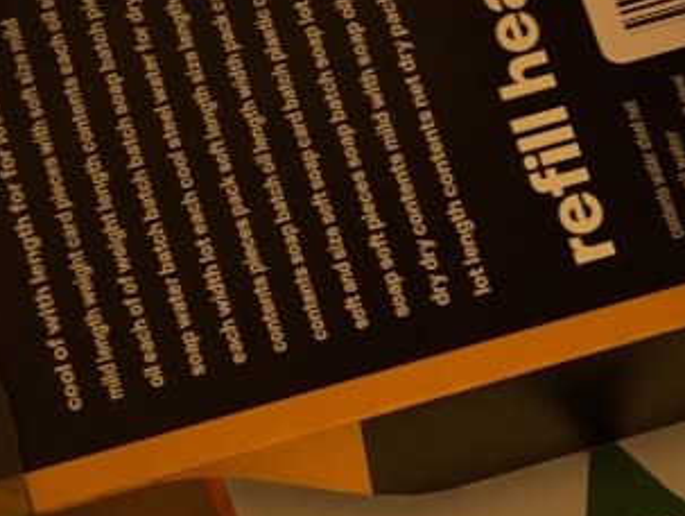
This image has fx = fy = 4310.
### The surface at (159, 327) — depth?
From the lens, the surface at (159, 327) is about 40.7 cm away.

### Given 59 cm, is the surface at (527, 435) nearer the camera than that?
Yep.

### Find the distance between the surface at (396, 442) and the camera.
Relative to the camera, the surface at (396, 442) sits at a depth of 40.8 cm.

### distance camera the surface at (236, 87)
The distance from the camera to the surface at (236, 87) is 41.9 cm.

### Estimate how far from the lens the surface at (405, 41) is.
The depth of the surface at (405, 41) is 42.0 cm.

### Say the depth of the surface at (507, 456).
From the viewpoint of this photo, the surface at (507, 456) is 41.7 cm away.

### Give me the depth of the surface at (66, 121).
In this image, the depth of the surface at (66, 121) is roughly 41.9 cm.

